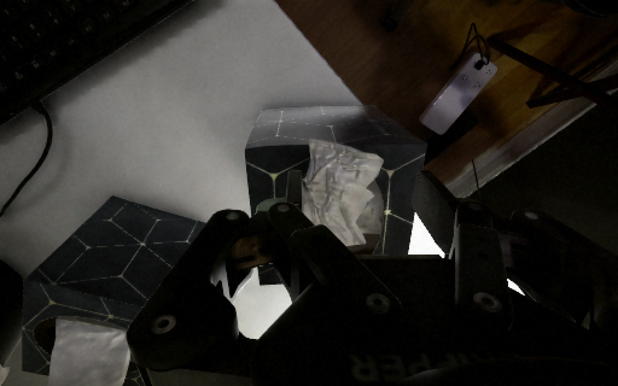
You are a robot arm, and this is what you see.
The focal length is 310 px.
Now find how far the black keyboard cable near (28,177) is from point (551,132).
=> 128.3 cm
The black keyboard cable near (28,177) vs point (501,133): is the first one nearer the camera?
=> yes
Please tell me the depth of point (551,132) as seen from the camera.
=> 101.1 cm
How much is the distance from point (307,83) to point (304,220)?
=> 21.8 cm
Which is nearer to the camera, would you say: point (304,220) or point (541,130)?
=> point (304,220)
Point (541,130) and point (501,133): distance?
=> 11.5 cm
